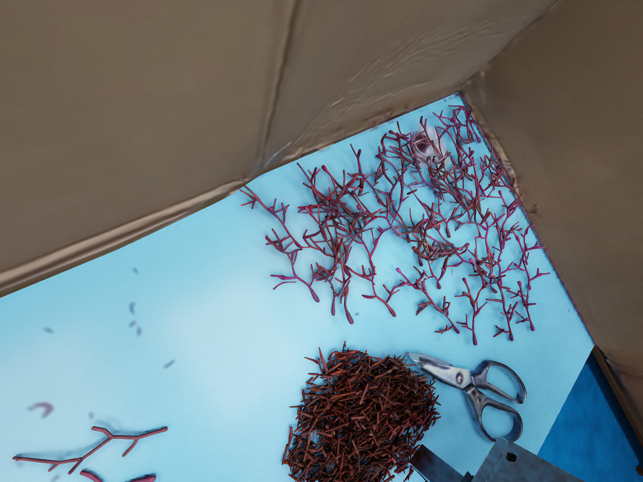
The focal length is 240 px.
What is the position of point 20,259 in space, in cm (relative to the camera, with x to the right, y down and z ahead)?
(-20.7, 1.3, 16.5)

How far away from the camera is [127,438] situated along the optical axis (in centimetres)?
18.2

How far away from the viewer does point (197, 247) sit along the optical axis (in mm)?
226

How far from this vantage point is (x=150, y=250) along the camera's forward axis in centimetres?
21.2

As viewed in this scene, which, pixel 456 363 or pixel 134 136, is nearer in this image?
pixel 134 136

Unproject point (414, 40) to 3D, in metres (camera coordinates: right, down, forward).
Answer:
(0.081, -0.175, 0.209)

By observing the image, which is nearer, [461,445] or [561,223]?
[461,445]

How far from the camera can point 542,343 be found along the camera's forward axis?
385 millimetres

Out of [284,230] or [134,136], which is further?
[284,230]

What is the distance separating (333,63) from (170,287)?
22.6 cm

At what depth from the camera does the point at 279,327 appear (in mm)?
242

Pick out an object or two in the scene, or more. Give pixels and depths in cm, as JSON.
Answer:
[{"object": "silver scissors", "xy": [473, 381], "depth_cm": 30.7}, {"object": "twig", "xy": [458, 145], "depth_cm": 35.8}]

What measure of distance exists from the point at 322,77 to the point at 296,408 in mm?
294

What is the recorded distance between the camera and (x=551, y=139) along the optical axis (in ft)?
1.13

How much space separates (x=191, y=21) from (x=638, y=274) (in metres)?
0.57

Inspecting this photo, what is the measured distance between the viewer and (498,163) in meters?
0.41

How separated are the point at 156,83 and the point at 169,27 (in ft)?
0.08

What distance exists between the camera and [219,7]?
0.301 ft
